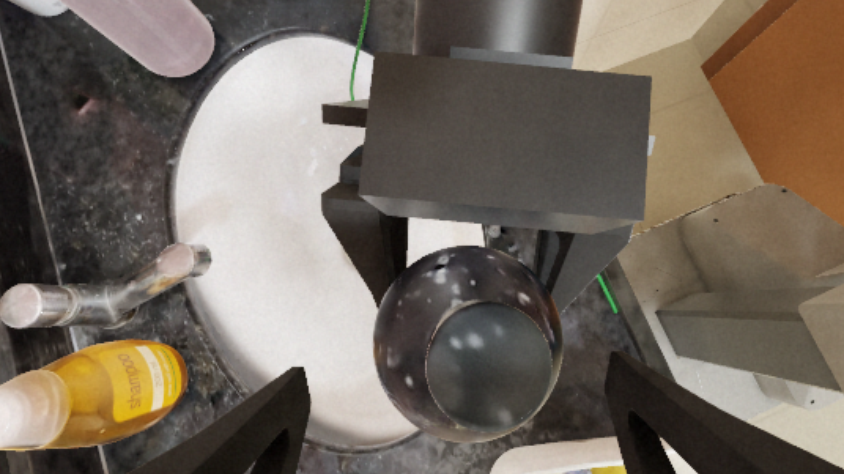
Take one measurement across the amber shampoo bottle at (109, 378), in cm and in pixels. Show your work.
Physical span ≈ 6.8 cm
Edges: (107, 342), (115, 440)
Span in the image = √((115 − 107)² + (440 − 342)²) = 98 px
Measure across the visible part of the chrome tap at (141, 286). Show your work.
Physical span ≈ 11.3 cm
Edges: (70, 313), (212, 261)
Span in the image = √((212 − 70)² + (313 − 261)²) = 151 px
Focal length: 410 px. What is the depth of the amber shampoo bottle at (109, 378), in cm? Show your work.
Depth = focal length × physical span / span in the image = 410 × 6.8 / 98 = 28.4 cm
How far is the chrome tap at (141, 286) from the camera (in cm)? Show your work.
Depth = focal length × physical span / span in the image = 410 × 11.3 / 151 = 30.7 cm
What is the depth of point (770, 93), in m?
1.187
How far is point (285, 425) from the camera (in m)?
0.096
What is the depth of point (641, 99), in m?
0.062
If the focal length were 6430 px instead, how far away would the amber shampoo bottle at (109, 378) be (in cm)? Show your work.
Depth = focal length × physical span / span in the image = 6430 × 6.8 / 98 = 446.2 cm
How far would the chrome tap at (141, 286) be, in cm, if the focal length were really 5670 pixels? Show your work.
Depth = focal length × physical span / span in the image = 5670 × 11.3 / 151 = 424.3 cm
